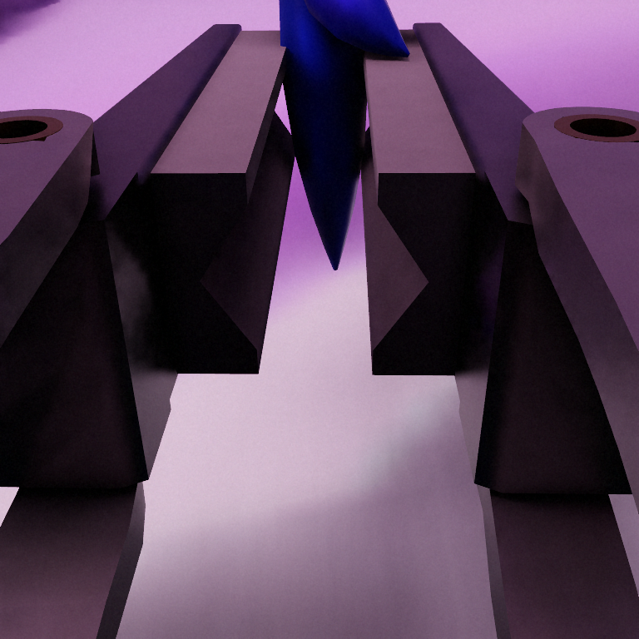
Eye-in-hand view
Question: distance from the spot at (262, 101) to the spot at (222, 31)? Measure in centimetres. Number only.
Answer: 3.6

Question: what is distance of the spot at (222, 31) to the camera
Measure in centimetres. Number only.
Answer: 10.6

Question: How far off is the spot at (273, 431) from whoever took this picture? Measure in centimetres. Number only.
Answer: 14.1

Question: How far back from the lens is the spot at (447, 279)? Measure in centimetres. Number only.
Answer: 6.3

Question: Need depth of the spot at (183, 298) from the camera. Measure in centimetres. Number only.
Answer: 6.4

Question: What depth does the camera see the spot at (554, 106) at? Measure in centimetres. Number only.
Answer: 17.1

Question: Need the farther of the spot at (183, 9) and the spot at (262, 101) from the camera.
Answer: spot at (183, 9)

